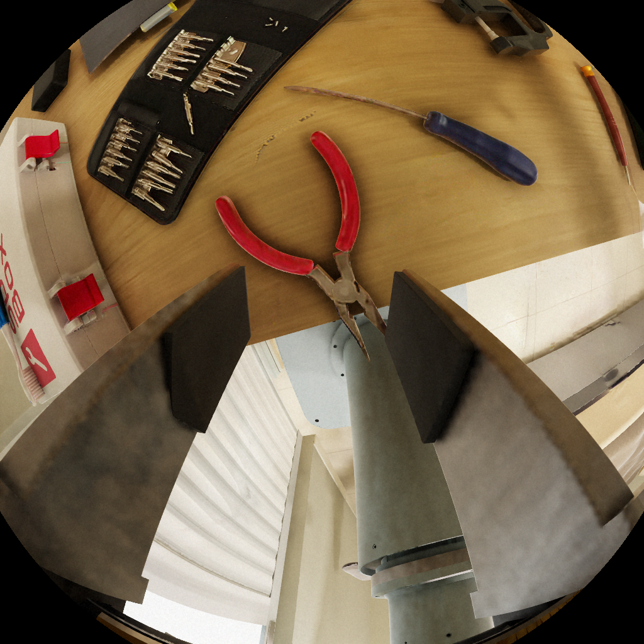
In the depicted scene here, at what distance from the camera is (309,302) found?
0.464 feet

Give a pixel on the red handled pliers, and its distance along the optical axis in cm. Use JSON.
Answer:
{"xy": [348, 195], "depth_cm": 10.9}

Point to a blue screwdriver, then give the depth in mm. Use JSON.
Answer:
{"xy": [519, 164], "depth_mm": 87}

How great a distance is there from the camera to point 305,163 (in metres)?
0.113

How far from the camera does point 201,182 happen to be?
11.7 cm

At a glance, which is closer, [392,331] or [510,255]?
[392,331]

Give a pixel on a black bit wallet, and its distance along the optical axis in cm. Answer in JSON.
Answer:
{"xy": [133, 134], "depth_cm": 10.0}

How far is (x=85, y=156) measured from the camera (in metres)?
0.105

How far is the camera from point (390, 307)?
0.091m

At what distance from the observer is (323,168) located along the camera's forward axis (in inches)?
4.49

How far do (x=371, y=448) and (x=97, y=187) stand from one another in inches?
15.08

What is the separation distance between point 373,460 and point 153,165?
34.6cm

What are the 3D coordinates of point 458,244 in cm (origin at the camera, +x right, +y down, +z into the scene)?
(7.6, -4.3, 12.4)

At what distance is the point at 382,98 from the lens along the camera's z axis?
9.6 cm

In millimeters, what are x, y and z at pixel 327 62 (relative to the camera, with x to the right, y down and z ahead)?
(3, -140, 88)

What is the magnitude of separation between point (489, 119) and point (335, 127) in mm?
92

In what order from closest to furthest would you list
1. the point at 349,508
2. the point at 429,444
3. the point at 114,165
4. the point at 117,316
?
the point at 114,165 < the point at 117,316 < the point at 429,444 < the point at 349,508

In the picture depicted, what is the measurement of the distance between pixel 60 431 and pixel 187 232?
0.137 meters

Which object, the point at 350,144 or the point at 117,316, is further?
the point at 117,316

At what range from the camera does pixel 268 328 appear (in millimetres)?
149
